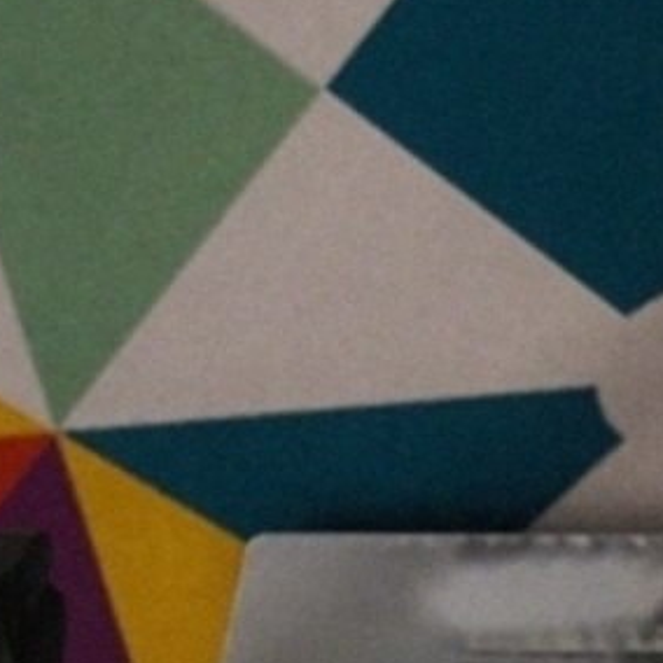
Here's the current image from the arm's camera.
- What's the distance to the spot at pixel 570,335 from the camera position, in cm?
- Its depth is about 17.3 cm.
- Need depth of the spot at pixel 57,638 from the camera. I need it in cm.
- Approximately 8.9 cm.
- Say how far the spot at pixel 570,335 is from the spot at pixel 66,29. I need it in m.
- Approximately 0.109 m.
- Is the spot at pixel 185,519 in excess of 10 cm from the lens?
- Yes.
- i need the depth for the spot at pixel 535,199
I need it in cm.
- 15.9 cm.
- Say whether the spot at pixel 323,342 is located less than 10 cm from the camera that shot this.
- No.
